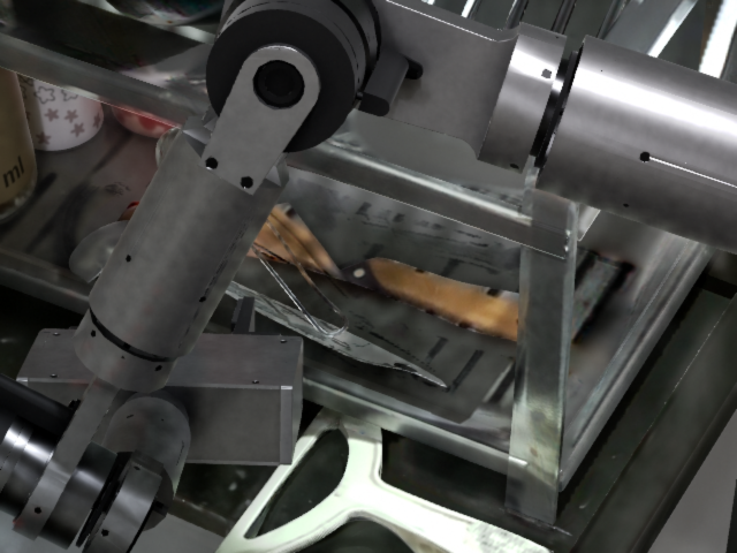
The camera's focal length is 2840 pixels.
Could you estimate how far the metal utensil located at (379, 357) is from the camera? Round it. Reply in plain English. The estimated depth of the metal utensil located at (379, 357) from the camera is 1.7m.
Could you estimate how far the wooden handled utensil located at (457, 302) is from the camera? Round it. Reply in plain English. The estimated depth of the wooden handled utensil located at (457, 302) from the camera is 1.7m.
Could you estimate how far the spot at (273, 236) is from the camera? Round it. Reply in plain English. The estimated depth of the spot at (273, 236) from the camera is 1.8m.
Could you estimate how far the spot at (314, 61) is from the camera? Round it. Reply in plain English. The estimated depth of the spot at (314, 61) from the camera is 1.1m.
Could you estimate how far the spot at (317, 148) is from the camera? Round it. Reply in plain English. The estimated depth of the spot at (317, 148) from the camera is 1.6m.
Could you estimate how far the spot at (411, 353) is from the camera? Round it. Reply in plain English. The estimated depth of the spot at (411, 353) from the camera is 1.7m.
